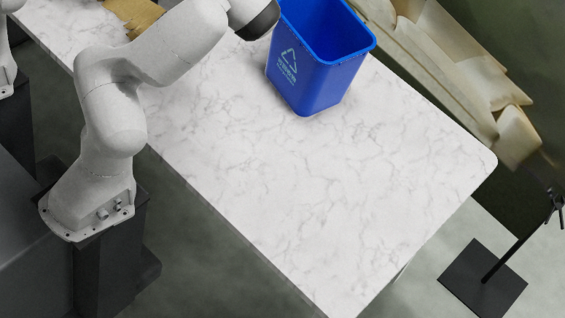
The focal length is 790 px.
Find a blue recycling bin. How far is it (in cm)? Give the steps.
Location: (299, 60)
Opposite edges: (271, 83), (353, 10)
Apparent size = √((353 - 271)² + (83 - 10)²) = 110 px
Actual size ≈ 29.4 cm
Depth = focal length · actual size / apparent size = 790 · 29.4 / 110 = 211.1 cm
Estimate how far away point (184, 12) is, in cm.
143.1
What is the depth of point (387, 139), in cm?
207.3
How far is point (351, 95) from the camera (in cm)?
214.2
